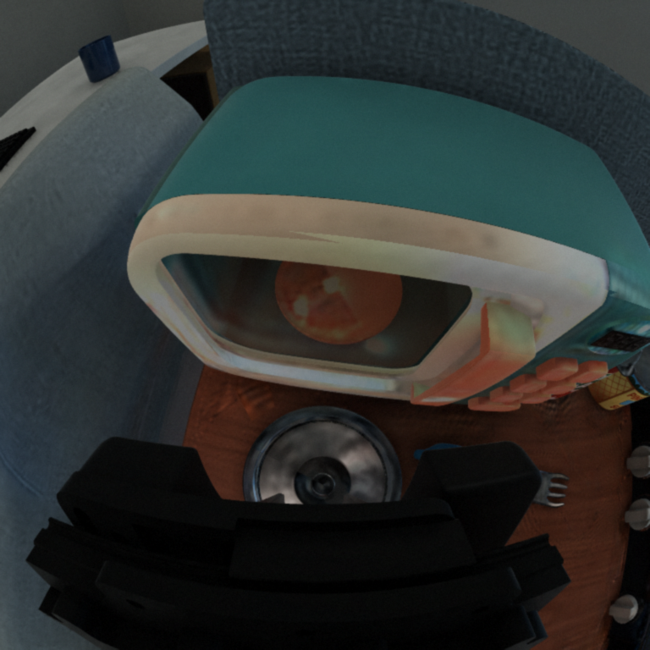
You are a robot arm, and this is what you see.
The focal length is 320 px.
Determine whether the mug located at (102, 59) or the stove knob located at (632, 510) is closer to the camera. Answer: the stove knob
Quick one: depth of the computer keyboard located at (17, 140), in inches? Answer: 13 inches
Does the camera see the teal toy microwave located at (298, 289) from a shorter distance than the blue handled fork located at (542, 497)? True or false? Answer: true
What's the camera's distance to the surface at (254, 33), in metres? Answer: 0.11 metres
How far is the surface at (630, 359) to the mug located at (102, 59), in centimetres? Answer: 92 centimetres
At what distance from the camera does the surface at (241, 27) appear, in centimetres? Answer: 11 centimetres
